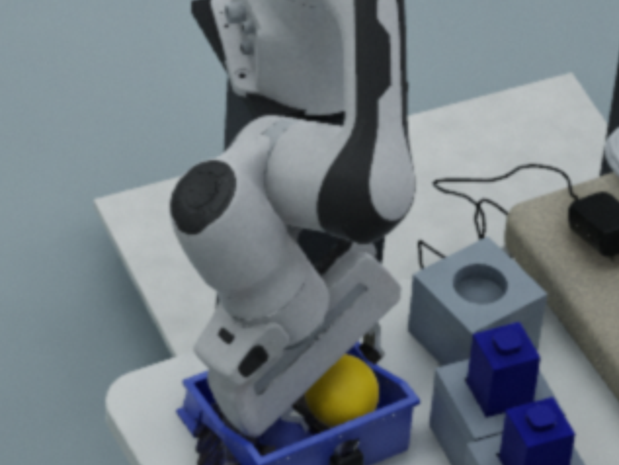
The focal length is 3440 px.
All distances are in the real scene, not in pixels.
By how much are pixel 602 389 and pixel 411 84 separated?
137.8 cm

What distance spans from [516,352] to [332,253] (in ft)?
0.62

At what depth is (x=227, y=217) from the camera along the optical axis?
9.868ft

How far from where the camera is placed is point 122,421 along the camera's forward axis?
10.666 ft

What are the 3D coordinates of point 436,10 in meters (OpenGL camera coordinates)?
(0.174, 0.305, -4.743)

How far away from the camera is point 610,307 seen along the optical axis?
3323 mm

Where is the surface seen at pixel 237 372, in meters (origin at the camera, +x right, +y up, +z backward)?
(-0.065, -0.126, -3.095)

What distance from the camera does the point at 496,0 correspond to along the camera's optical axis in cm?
476.3

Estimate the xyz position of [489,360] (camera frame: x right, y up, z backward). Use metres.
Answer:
(0.163, -0.116, -3.136)

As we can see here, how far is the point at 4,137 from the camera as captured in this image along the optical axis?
4525mm

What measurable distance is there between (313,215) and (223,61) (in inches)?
27.86

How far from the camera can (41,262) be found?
4.37 meters

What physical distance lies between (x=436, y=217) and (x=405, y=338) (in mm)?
1049

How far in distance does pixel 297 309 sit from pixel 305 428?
16.1cm

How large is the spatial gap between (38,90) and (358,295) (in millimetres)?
1503

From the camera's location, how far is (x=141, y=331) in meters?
4.30

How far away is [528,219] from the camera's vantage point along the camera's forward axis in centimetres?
339.9

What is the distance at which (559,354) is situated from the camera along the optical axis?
10.961 feet
